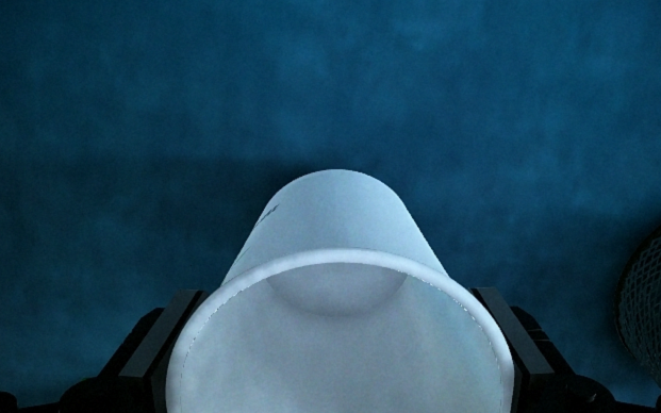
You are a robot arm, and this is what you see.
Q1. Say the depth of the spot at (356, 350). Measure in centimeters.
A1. 18.1 cm

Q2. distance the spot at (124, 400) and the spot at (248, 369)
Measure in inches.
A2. 2.2 in

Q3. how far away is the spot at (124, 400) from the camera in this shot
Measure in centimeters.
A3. 10.2 cm

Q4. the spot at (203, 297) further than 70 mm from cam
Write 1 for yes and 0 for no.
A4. 1

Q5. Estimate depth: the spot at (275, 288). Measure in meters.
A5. 0.194 m

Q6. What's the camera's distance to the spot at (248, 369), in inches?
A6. 6.2 in

